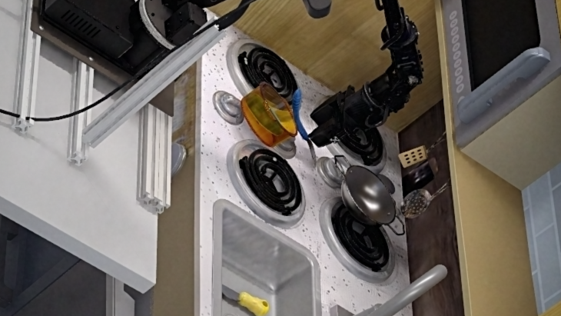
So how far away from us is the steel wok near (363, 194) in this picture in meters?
approximately 3.21 meters
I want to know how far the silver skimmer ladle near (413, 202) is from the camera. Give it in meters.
approximately 3.19 meters
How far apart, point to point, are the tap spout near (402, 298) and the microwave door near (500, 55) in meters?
approximately 0.39 meters
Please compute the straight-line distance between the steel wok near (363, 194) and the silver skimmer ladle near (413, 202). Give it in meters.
approximately 0.07 meters
